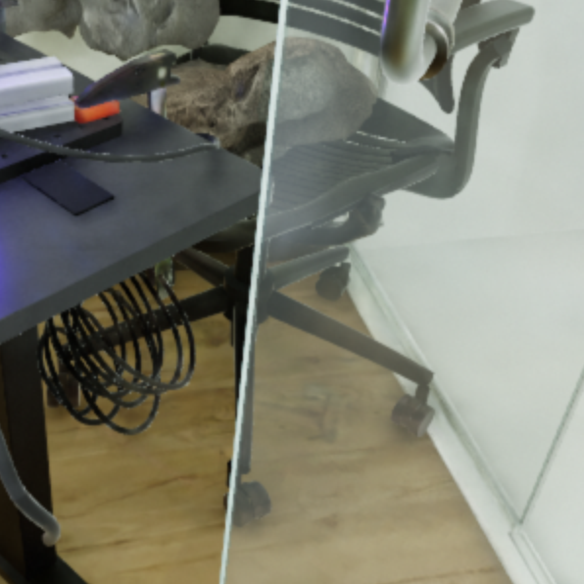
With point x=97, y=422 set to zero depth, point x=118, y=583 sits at 0.49 m.
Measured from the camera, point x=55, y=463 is 1.45 m away.
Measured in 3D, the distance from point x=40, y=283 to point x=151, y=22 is 0.83 m.
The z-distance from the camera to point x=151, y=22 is 1.34 m.
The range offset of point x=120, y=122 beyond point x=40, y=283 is 0.16 m.
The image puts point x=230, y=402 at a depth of 1.60 m.
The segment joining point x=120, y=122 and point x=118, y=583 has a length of 0.76 m.
